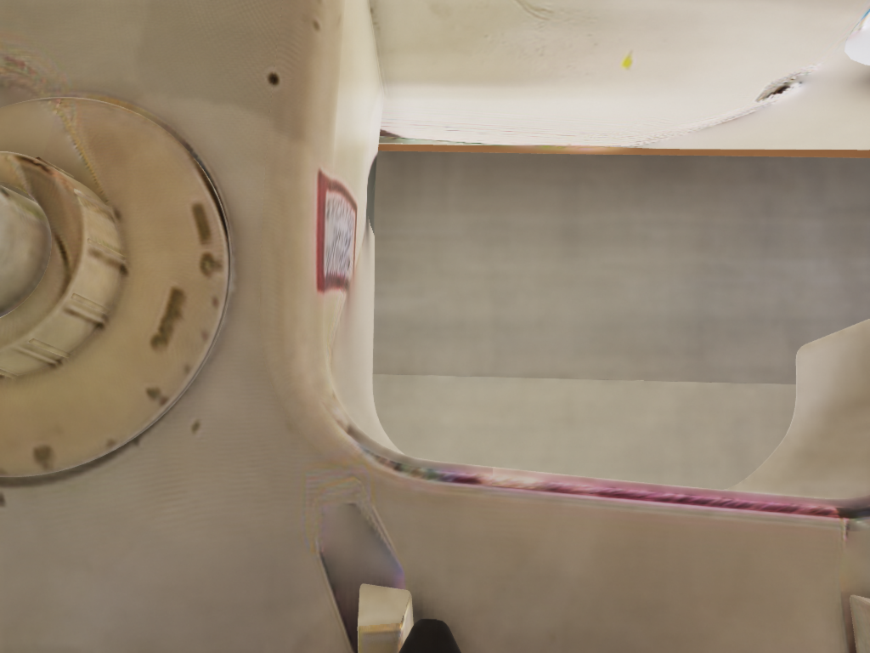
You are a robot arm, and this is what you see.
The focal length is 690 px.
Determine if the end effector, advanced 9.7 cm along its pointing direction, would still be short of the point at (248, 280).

Nope.

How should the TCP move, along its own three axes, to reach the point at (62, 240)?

Left 6.5 cm, up 5.8 cm, forward 3.2 cm.

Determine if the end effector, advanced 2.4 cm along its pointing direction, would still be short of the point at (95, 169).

Yep.

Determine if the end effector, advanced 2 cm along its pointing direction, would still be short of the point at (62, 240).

Yep.

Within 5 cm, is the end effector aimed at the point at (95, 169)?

Nope.

